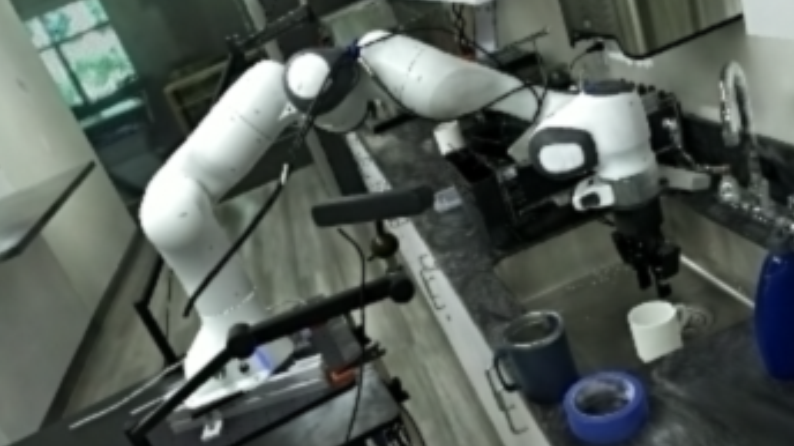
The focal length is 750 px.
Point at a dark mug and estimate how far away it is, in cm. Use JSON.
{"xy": [543, 354], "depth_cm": 103.5}
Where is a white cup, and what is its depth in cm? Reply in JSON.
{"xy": [661, 326], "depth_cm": 125.0}
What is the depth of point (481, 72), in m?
1.198
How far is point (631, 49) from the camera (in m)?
1.276
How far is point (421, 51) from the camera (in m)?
1.167
